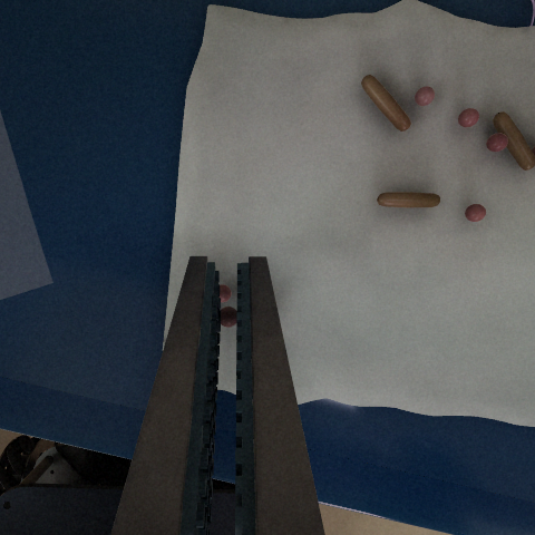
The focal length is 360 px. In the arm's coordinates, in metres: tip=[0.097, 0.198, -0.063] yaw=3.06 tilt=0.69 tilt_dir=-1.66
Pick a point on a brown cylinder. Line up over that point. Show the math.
Brown cylinder: pixel (514, 136)
Where the gripper would land: (230, 286)
Error right in the picture ≈ 0.098 m
Error up in the picture ≈ 0.052 m
Picture right, in the arm's axes = (cos(yaw), sin(yaw)) = (cos(3.06), sin(3.06)) = (-0.997, 0.082)
Picture up, in the arm's axes = (-sin(yaw), cos(yaw)) = (-0.082, -0.997)
Move = error right · picture right + error up · picture up = 0.098 · (-0.997, 0.082) + 0.052 · (-0.082, -0.997) = (-0.102, -0.044) m
Target = tip + move = (0.097, 0.198) + (-0.102, -0.044) = (-0.005, 0.154) m
Length of the move = √((-0.102)² + (-0.044)²) = 0.111 m
Lined up before the move (within 0.02 m)? 0.111 ≥ 0.02, so no
